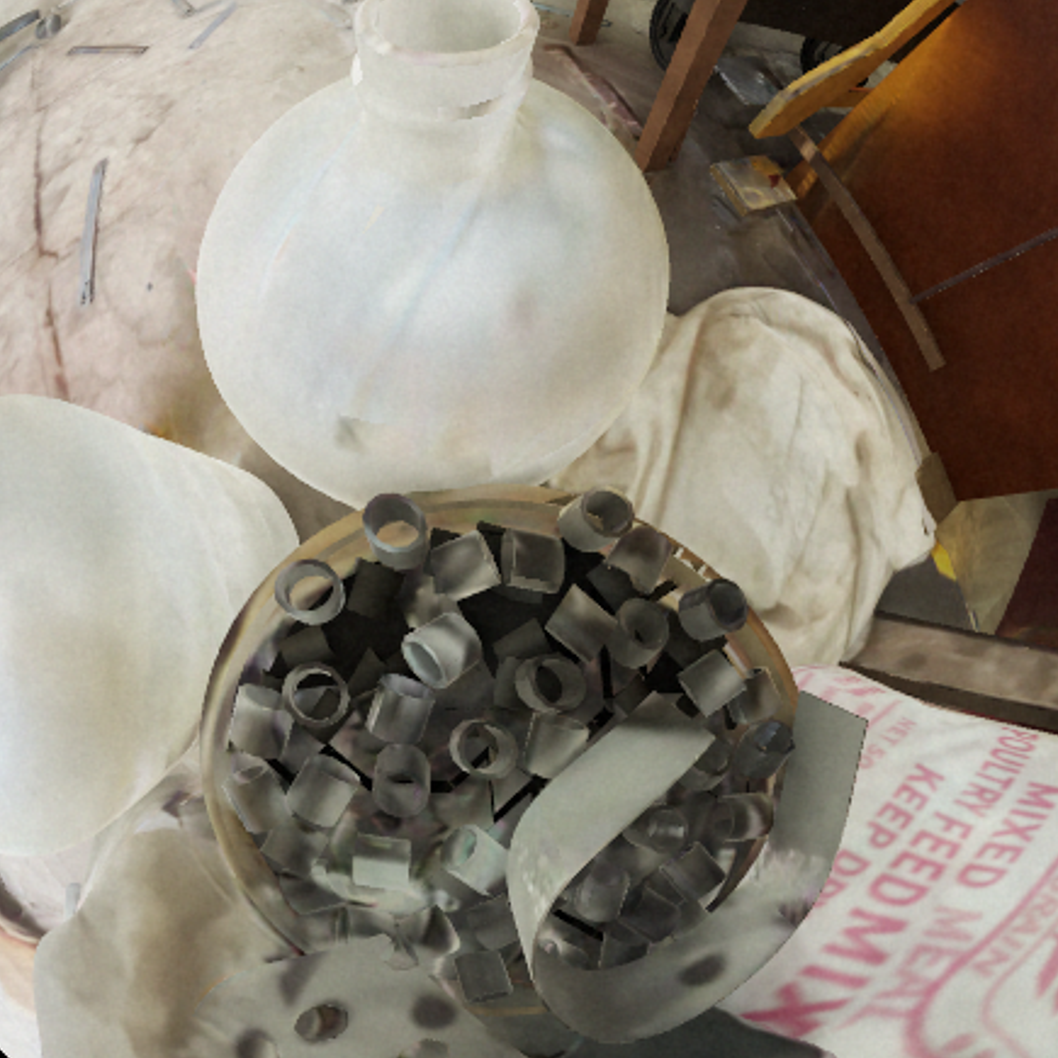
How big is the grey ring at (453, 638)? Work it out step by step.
Physical size ≈ 2.6 cm
Edges: (426, 622), (459, 677)
Size in the image = √((459 - 426)² + (677 - 622)²) = 64 px
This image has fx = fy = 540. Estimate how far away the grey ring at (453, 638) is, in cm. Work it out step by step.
Distance from the camera = focal length × physical size / size in the image = 540 × 2.6 / 64 = 21.9 cm
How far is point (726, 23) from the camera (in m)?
0.39
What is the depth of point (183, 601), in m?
0.26
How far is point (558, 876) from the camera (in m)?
0.15
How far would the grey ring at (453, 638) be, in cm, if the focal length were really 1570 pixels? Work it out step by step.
Distance from the camera = focal length × physical size / size in the image = 1570 × 2.6 / 64 = 63.8 cm
